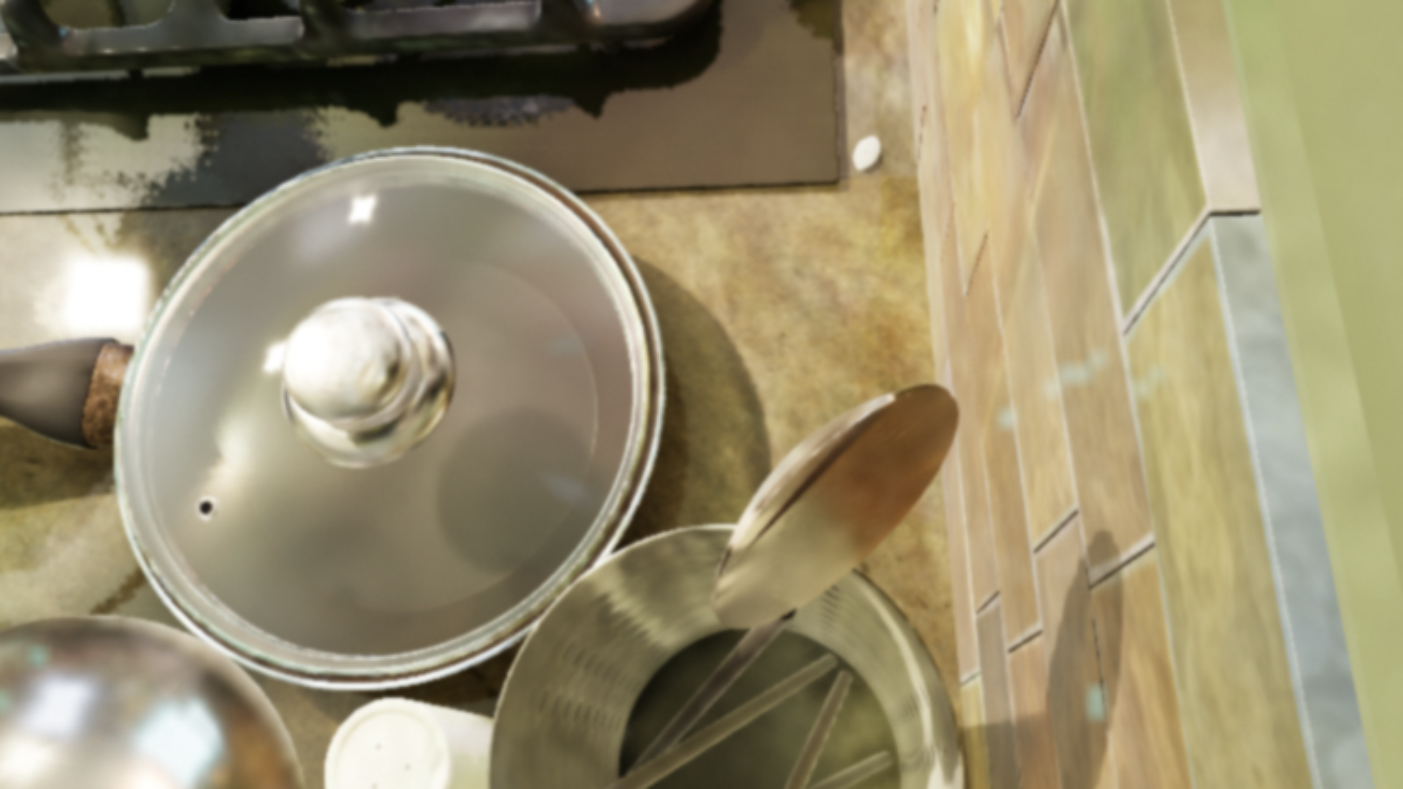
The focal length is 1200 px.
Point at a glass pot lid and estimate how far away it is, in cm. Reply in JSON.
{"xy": [366, 506], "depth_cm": 40.0}
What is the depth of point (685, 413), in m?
0.460
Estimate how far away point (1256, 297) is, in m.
0.157
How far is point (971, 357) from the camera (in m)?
0.358
